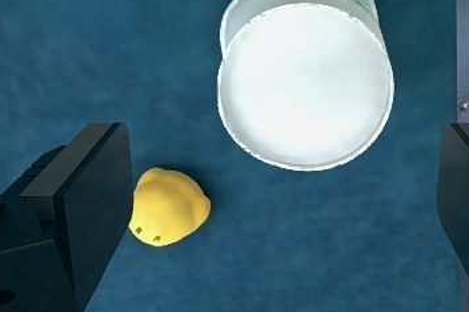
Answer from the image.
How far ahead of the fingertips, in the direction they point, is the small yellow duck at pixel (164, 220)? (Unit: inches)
4.2 in
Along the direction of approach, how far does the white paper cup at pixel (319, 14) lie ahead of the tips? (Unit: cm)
6.0 cm
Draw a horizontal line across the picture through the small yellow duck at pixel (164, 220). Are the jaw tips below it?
no
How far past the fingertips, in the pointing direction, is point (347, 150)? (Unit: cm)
6.0 cm
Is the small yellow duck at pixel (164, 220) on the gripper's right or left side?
left
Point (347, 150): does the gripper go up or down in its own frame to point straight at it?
down
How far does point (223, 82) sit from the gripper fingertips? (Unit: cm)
6.3 cm
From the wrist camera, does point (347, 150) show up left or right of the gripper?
right
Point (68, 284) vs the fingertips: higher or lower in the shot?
lower
